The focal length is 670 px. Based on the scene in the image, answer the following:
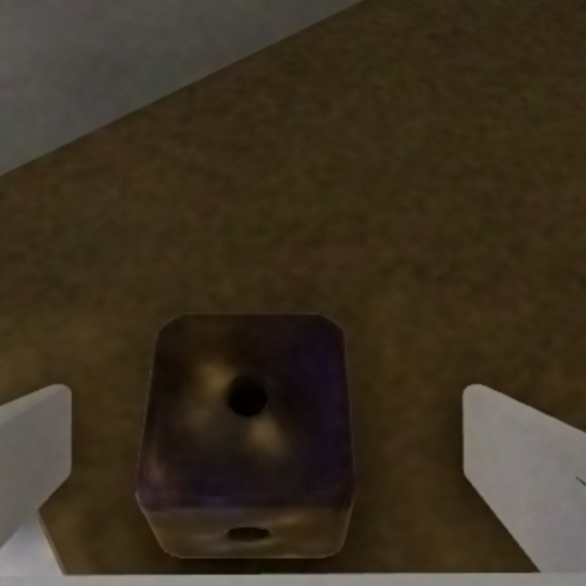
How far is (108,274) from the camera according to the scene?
181 millimetres

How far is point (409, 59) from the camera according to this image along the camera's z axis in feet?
0.78

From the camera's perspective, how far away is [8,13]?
0.554ft

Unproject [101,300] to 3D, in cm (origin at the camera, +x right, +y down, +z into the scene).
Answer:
(-5.0, 0.2, 17.6)

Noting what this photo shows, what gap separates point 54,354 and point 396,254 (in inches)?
3.68

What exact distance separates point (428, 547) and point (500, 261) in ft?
0.26

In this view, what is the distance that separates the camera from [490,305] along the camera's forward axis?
0.18 meters

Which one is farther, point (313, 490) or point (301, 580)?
point (313, 490)

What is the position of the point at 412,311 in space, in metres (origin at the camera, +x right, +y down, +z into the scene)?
(0.031, 0.005, 0.175)

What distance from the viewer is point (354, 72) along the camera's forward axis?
23.2 cm

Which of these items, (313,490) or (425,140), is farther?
(425,140)

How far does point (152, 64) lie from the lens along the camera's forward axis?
21.1cm

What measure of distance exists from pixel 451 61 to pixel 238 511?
0.18 meters

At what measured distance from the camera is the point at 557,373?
16.5 cm

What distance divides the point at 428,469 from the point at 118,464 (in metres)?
0.07

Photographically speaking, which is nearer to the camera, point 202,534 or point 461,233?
point 202,534

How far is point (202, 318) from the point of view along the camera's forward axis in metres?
0.13

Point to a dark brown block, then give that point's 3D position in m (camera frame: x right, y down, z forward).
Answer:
[240, 461], at (-0.009, 0.028, 0.113)
